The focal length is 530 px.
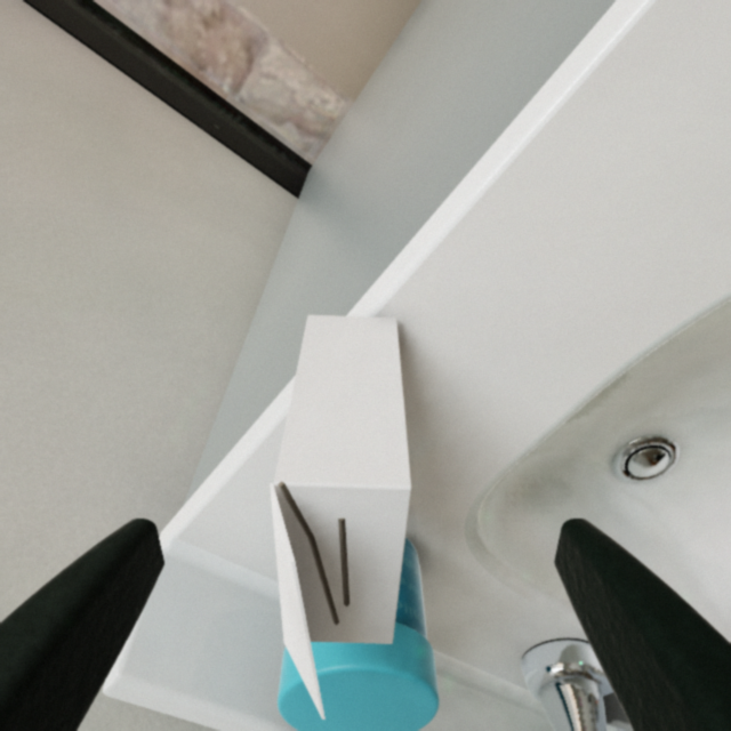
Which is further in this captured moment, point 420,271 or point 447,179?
point 447,179

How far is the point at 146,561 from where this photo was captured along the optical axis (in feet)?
0.324

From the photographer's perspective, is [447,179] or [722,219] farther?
[447,179]

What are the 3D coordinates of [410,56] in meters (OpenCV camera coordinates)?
(0.049, -0.336, 0.575)

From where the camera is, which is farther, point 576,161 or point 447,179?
point 447,179

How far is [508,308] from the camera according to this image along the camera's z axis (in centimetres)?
20.3

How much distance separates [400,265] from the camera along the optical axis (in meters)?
0.202

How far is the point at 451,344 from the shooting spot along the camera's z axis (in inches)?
8.32

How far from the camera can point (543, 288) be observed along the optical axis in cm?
19.8

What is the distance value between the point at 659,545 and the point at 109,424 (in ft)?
1.458

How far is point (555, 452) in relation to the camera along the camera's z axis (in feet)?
1.319

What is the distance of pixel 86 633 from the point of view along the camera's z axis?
82 mm

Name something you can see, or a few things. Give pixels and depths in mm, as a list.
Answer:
- white box (337, 387): 164 mm

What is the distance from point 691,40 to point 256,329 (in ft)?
1.209

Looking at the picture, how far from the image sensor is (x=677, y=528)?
0.459 meters

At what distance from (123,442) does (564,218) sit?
292 millimetres

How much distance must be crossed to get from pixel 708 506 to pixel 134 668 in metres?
0.449

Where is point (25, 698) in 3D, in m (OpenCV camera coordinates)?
(-0.045, 0.044, 0.070)
